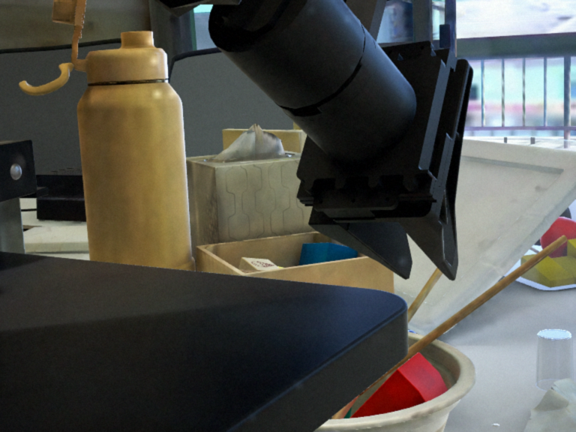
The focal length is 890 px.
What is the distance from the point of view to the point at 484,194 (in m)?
0.80

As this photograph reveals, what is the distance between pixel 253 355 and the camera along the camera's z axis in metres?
0.24

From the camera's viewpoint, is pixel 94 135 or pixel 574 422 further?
pixel 94 135

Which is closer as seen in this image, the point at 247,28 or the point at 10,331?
the point at 10,331

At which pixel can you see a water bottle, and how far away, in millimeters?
[127, 226], 749 millimeters

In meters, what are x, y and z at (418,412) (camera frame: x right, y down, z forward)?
(0.059, 0.089, 0.404)

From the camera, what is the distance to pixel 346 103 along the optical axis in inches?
16.64

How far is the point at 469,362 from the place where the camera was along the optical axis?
468 mm

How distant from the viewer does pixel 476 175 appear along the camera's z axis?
32.95 inches

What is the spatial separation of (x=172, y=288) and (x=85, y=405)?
105 millimetres

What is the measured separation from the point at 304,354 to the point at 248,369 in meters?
0.02

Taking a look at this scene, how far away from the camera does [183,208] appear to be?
0.78 meters

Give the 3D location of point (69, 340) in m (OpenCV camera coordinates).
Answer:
(-0.063, 0.036, 0.256)

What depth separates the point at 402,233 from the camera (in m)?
0.53

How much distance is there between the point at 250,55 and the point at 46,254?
30.71 inches

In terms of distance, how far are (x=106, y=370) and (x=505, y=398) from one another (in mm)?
398

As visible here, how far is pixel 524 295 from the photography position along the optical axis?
81.6 cm

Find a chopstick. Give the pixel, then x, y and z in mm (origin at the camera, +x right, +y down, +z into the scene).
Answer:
(416, 305), at (77, 54, 535)
